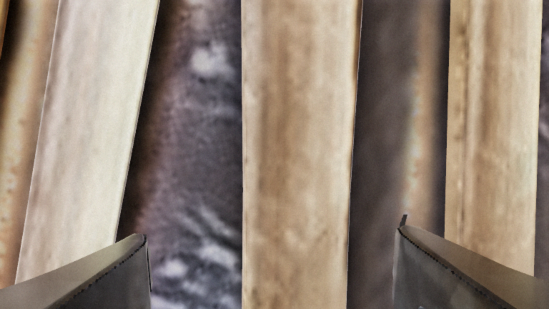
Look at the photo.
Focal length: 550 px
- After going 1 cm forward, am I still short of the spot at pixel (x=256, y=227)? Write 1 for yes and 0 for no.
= 1
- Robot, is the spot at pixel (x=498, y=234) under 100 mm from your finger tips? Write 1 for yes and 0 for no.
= 1
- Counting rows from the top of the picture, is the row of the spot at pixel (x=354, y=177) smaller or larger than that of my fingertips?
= smaller
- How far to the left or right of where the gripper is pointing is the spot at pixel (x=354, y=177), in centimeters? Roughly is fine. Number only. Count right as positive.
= 2
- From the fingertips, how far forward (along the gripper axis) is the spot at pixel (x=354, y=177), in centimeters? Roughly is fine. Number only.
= 4
